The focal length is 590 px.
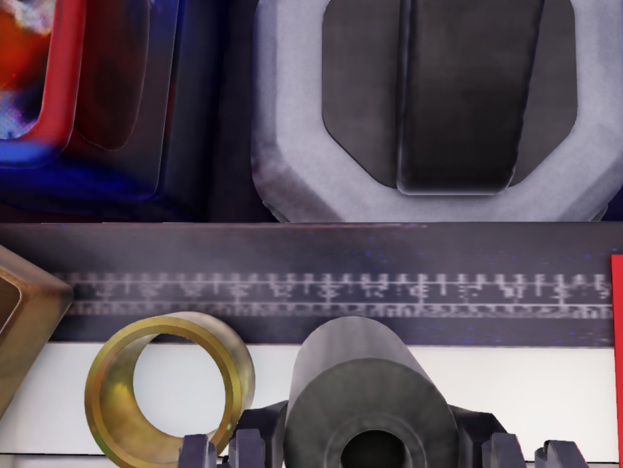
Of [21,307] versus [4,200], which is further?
[4,200]

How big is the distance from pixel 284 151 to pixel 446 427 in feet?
1.965

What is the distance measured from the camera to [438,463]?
170 mm

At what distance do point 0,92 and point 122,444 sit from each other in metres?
0.580

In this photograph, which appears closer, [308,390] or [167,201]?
[308,390]

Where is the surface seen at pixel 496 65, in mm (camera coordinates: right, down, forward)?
(186, -170, 595)

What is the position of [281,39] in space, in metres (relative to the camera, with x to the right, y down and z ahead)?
(-0.039, -0.250, 0.757)

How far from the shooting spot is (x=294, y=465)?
17.5 centimetres

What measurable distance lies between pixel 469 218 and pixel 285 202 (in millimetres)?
238

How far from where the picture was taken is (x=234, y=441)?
16.2 cm

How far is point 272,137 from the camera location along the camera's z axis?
75.7 cm

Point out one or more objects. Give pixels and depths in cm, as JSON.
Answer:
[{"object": "gold hollow cylinder", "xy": [161, 452], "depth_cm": 29.7}]

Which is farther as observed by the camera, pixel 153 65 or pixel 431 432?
pixel 153 65

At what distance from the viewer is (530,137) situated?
2.366 feet

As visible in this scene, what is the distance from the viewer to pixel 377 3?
2.440 ft

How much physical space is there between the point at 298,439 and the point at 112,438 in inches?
5.76

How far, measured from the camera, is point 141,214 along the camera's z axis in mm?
941

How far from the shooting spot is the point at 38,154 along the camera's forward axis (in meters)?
0.478
